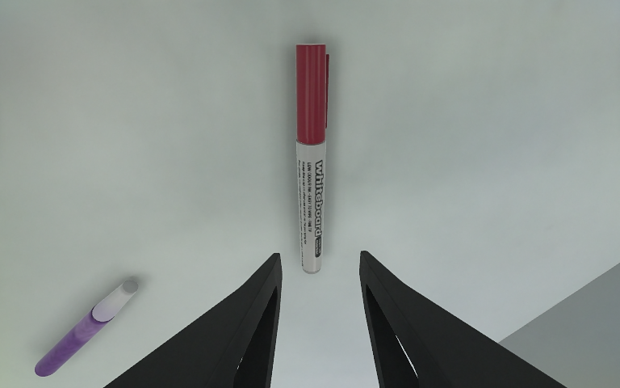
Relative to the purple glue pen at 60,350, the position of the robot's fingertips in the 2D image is higher.
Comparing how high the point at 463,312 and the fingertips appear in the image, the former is lower.
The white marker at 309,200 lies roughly 41 millimeters from the fingertips.
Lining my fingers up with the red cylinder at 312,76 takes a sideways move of 4 millimeters left.
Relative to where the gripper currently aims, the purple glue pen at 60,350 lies 191 millimeters left and 106 millimeters down.
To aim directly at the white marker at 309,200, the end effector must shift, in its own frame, up.
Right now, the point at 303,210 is 43 millimeters from the gripper tips.
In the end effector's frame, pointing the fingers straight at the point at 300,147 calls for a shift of 10 millimeters left and 44 millimeters up.
